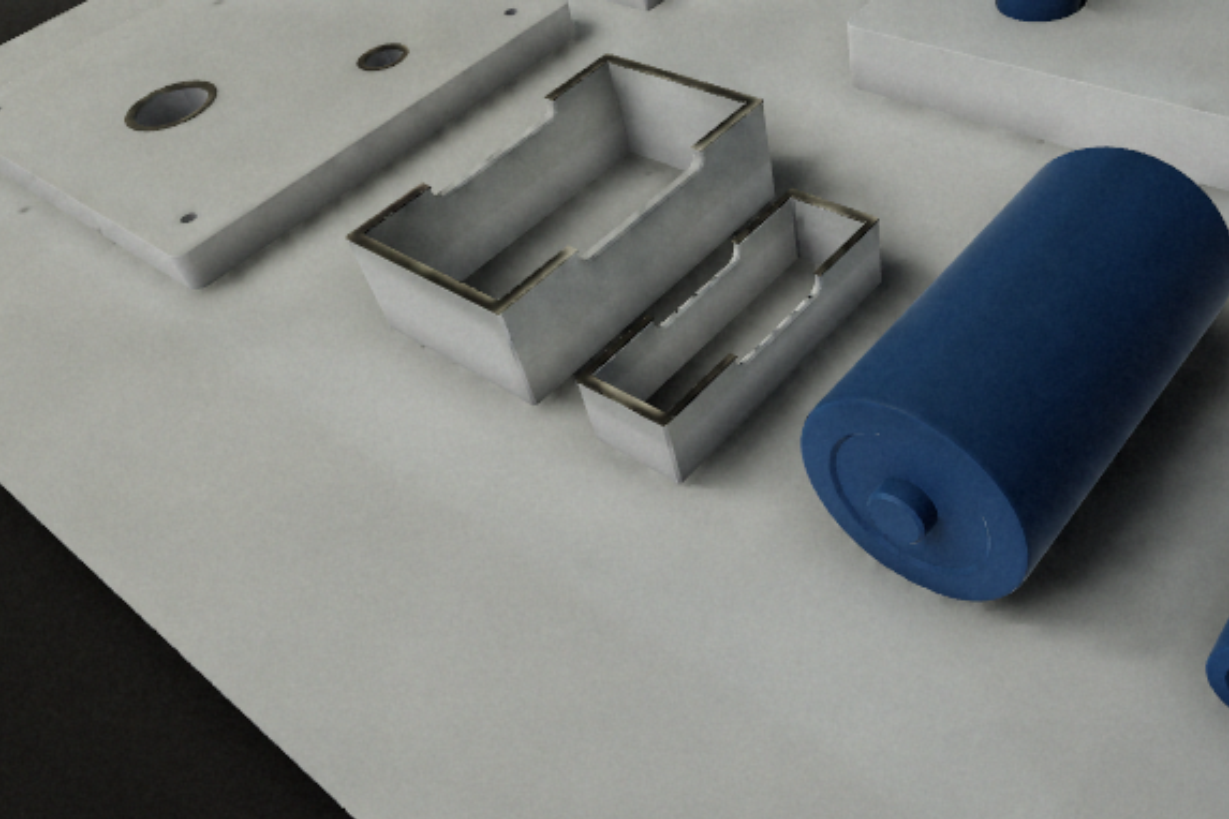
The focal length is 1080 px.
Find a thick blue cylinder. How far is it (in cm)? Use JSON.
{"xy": [1017, 412], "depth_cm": 12.2}
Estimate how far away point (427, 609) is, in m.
0.153
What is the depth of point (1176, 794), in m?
0.121
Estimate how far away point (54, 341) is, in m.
0.208
